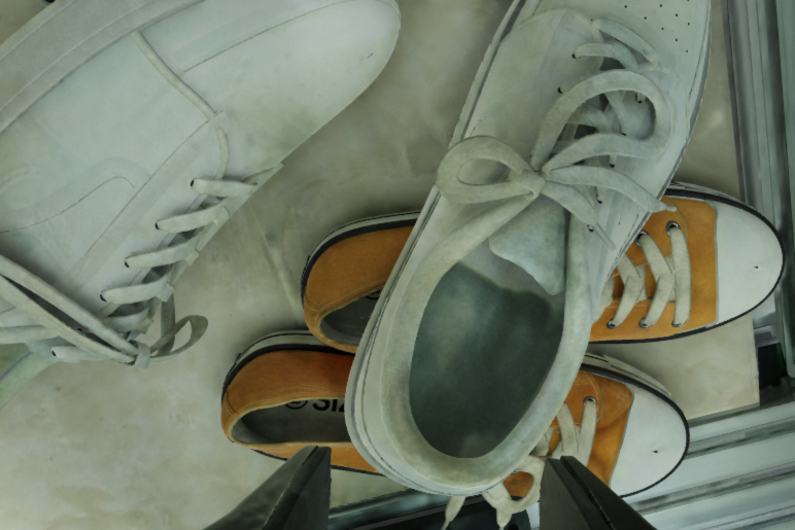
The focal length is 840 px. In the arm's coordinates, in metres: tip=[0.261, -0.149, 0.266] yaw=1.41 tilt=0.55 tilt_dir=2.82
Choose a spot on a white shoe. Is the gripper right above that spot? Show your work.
White shoe: at (540, 145)
Going straight down, the gripper lands at: (378, 185)
Error right in the image ~ 0.051 m
Error up in the image ~ 0.036 m
Image right, in the arm's axes = (cos(yaw), sin(yaw)) = (cos(1.41), sin(1.41)) = (0.160, 0.987)
Image up, in the arm's axes = (-sin(yaw), cos(yaw)) = (-0.987, 0.160)
Move = error right * image right + error up * image up = 0.051 * (0.160, 0.987) + 0.036 * (-0.987, 0.160) = (-0.027, 0.056) m
Target = tip + move = (0.261, -0.149) + (-0.027, 0.056) = (0.234, -0.093) m
Distance to move = sqrt((-0.027)**2 + 0.056**2) = 0.062 m
Lined up (within 0.02 m)? 0.062 >= 0.02, so no
